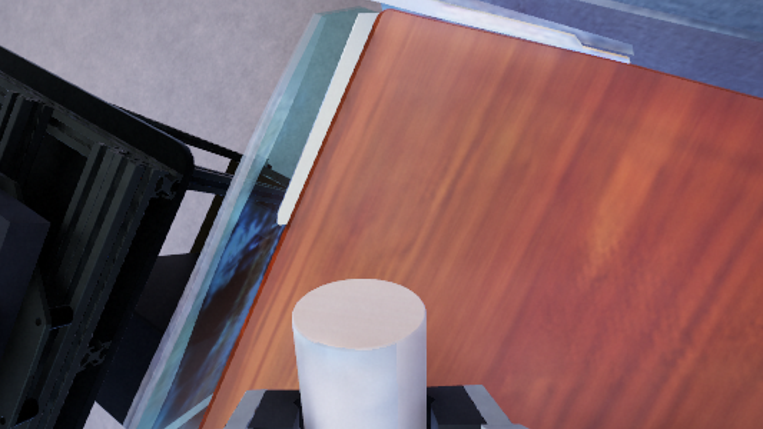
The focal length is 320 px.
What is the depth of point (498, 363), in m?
0.135
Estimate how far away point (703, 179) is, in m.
0.118
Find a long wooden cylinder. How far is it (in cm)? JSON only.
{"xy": [337, 373], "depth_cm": 6.0}
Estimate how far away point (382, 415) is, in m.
0.062
